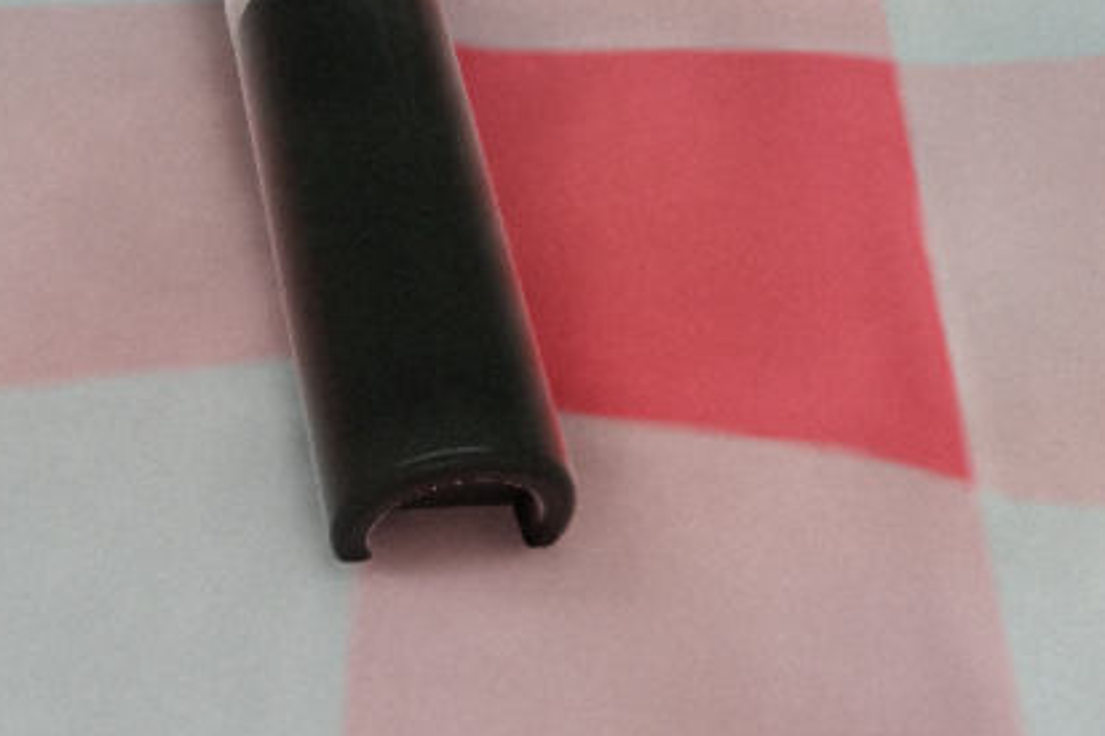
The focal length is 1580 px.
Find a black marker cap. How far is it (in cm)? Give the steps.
Location: (373, 191)
Edges: (278, 280), (505, 235)
Size in the image = √((505 − 278)² + (280 − 235)²) = 231 px
True size ≈ 1.5 cm
Distance from the camera = focal length × true size ÷ size in the image = 1580 × 1.5 ÷ 231 = 10.3 cm
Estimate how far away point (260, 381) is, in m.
0.101
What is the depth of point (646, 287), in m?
0.110
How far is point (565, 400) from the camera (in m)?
0.102
